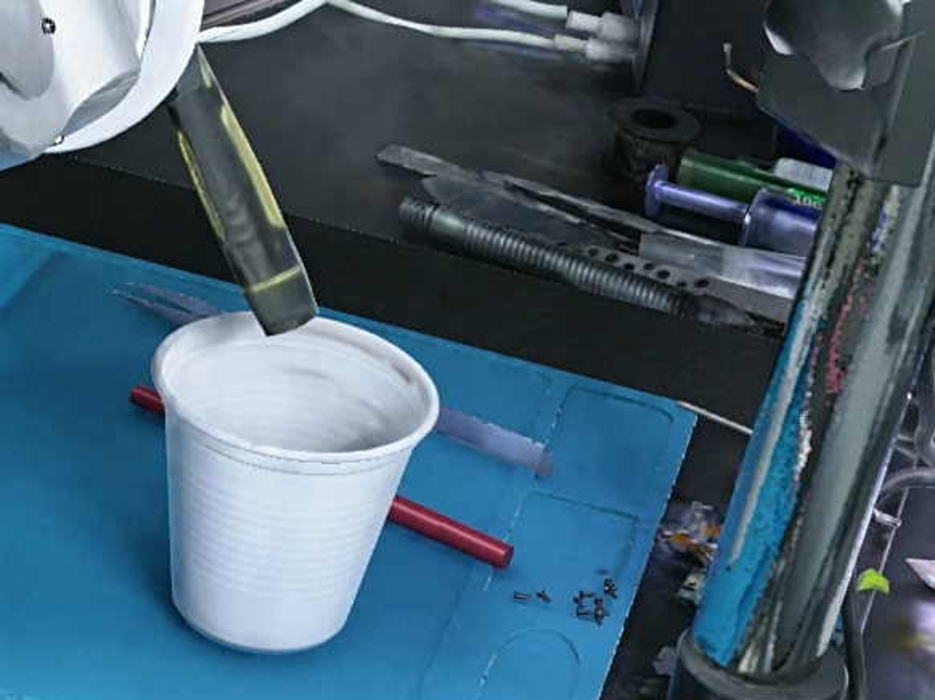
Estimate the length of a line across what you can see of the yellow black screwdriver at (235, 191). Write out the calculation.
Real size: about 1.6 cm
Endpoints: (204, 206), (264, 179)
Size in the image = sqrt((264 - 204)^2 + (206 - 179)^2) = 66 px
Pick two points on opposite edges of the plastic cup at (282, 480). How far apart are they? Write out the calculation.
Real size: about 5.7 cm
Endpoints: (168, 491), (404, 469)
Size in the image = sqrt((404 - 168)^2 + (491 - 469)^2) = 237 px
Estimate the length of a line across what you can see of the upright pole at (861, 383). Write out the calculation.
Real size: about 3.3 cm
Endpoints: (774, 358), (910, 397)
Size in the image = sqrt((910 - 774)^2 + (397 - 358)^2) = 141 px
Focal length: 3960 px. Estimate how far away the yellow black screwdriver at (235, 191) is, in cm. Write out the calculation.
Distance from the camera = focal length * real size / size in the image = 3960 * 1.6 / 66 = 96.0 cm
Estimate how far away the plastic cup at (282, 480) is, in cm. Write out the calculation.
Distance from the camera = focal length * real size / size in the image = 3960 * 5.7 / 237 = 95.2 cm
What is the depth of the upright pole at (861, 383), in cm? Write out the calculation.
Distance from the camera = focal length * real size / size in the image = 3960 * 3.3 / 141 = 92.7 cm
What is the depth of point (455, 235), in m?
1.219
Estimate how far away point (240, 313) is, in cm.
97.9
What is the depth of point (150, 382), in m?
1.083
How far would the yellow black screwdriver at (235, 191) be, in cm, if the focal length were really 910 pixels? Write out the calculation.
Distance from the camera = focal length * real size / size in the image = 910 * 1.6 / 66 = 22.1 cm
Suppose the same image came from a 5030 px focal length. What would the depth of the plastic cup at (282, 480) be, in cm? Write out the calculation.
Distance from the camera = focal length * real size / size in the image = 5030 * 5.7 / 237 = 121.0 cm
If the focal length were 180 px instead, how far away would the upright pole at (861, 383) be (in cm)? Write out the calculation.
Distance from the camera = focal length * real size / size in the image = 180 * 3.3 / 141 = 4.2 cm
